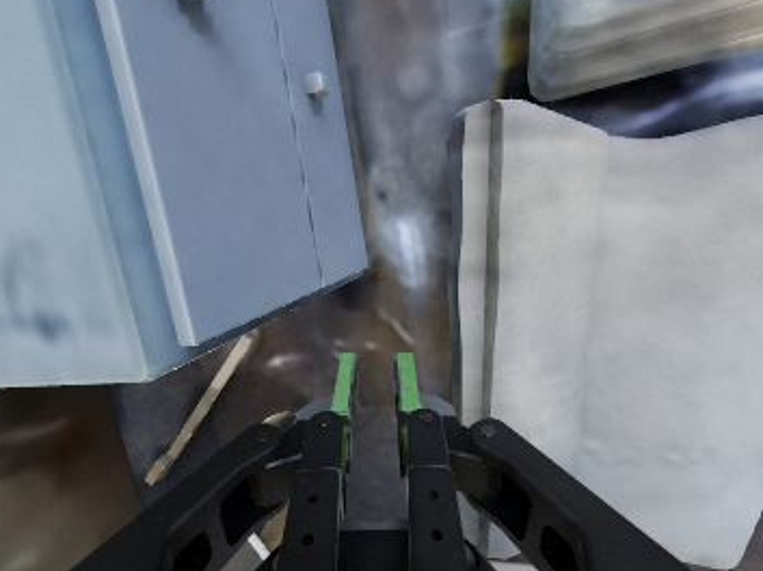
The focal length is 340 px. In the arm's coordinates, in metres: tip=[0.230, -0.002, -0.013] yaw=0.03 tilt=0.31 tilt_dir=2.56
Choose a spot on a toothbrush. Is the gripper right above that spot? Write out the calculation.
Toothbrush: at (186, 431)
Where the gripper would land: (396, 341)
Error right in the picture: about -0.155 m
Error up in the picture: about -0.078 m
Picture right, in the arm's axes = (cos(yaw), sin(yaw)) = (cos(0.03), sin(0.03)) = (1.000, 0.030)
Picture up, in the arm's axes = (-sin(yaw), cos(yaw)) = (-0.030, 1.000)
Move = error right * picture right + error up * picture up = -0.155 * (1.000, 0.030) + (-0.078) * (-0.030, 1.000) = (-0.153, -0.083) m
Target = tip + move = (0.230, -0.002) + (-0.153, -0.083) = (0.077, -0.085) m
Distance to move = sqrt((-0.153)^2 + (-0.083)^2) = 0.174 m
Lined up (within 0.02 m)? 0.174 >= 0.02, so no
